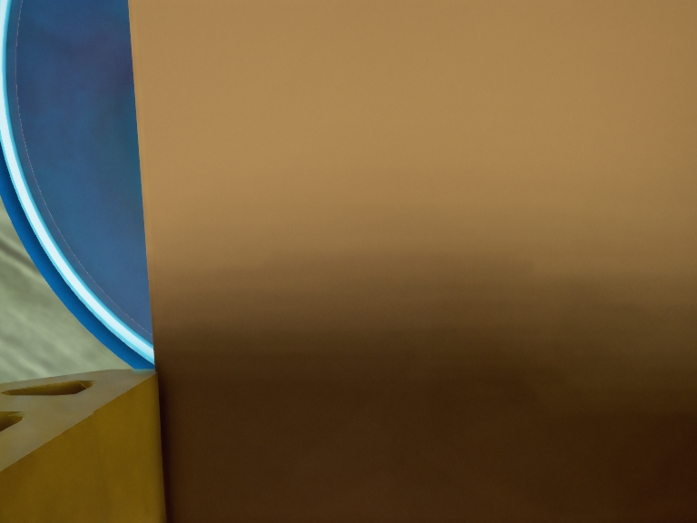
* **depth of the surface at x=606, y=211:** 8 cm
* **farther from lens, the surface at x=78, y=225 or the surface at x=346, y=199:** the surface at x=78, y=225
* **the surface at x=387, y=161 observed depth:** 8 cm
